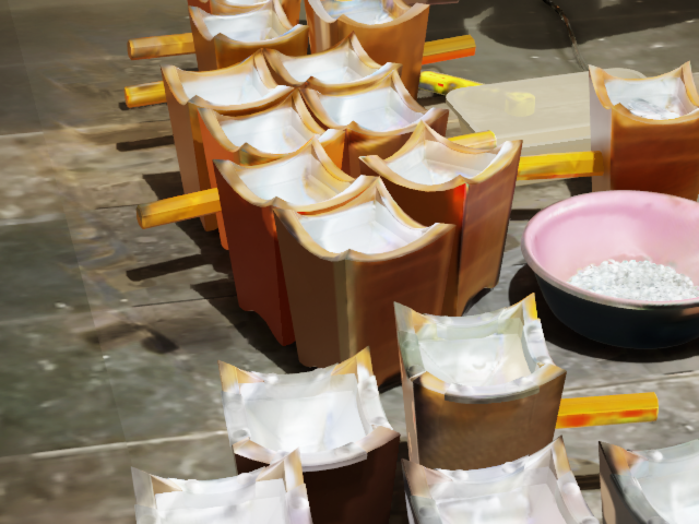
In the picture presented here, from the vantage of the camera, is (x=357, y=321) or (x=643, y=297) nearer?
(x=357, y=321)

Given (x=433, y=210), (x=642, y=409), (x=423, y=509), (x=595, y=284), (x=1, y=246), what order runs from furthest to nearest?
1. (x=1, y=246)
2. (x=595, y=284)
3. (x=433, y=210)
4. (x=642, y=409)
5. (x=423, y=509)

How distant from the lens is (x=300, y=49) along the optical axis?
1.34 metres

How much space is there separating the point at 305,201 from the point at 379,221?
0.08 m

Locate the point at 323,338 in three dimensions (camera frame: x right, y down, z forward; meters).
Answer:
(-0.018, 0.054, 1.034)

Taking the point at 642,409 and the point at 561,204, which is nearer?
the point at 642,409

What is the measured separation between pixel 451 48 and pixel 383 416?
2.200 ft

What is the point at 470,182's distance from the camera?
41.89 inches

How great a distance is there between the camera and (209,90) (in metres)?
1.27

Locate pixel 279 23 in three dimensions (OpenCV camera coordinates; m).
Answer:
(-0.066, -0.223, 1.382)

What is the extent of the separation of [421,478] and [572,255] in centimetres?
45.4

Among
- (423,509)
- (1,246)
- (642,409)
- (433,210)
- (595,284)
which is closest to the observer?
(423,509)

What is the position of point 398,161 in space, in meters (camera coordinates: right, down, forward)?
(0.037, -0.077, 1.127)

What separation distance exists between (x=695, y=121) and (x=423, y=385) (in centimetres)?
45.1

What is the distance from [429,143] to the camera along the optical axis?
3.784 feet

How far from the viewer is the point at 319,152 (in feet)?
3.68

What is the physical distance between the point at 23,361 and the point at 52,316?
0.06 metres

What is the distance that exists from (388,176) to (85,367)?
262 mm

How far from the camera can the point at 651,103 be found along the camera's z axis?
125.1cm

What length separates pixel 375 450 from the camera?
800 millimetres

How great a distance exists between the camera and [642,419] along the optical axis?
918mm

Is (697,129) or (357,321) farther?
(697,129)

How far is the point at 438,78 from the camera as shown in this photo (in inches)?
59.21
